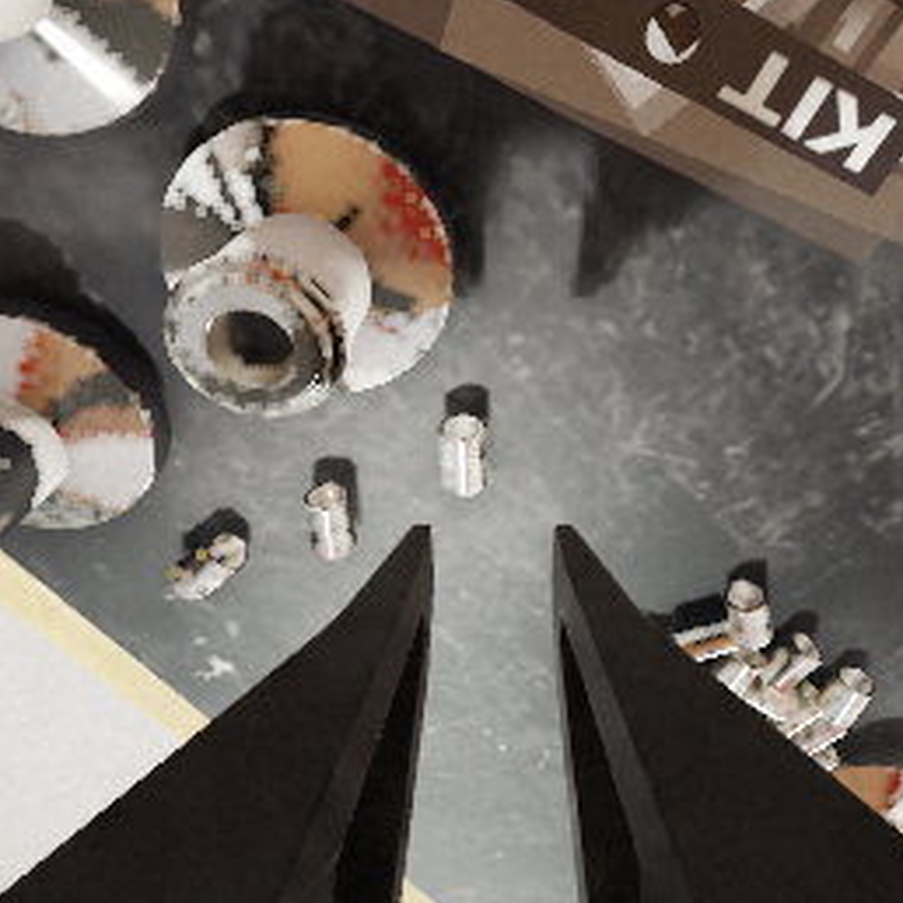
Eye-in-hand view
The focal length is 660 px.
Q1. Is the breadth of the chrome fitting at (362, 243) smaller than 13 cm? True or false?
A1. True.

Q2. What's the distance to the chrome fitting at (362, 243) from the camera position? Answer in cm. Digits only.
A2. 12

